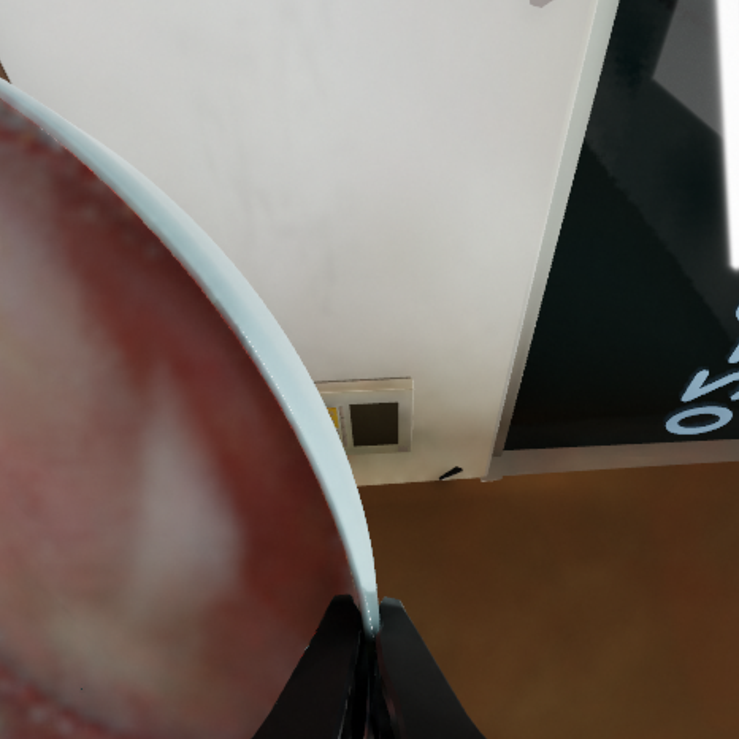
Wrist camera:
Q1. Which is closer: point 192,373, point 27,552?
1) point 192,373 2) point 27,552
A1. 1

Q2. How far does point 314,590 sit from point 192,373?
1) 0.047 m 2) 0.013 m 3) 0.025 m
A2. 1

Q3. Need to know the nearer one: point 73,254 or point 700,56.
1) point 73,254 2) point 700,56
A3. 1

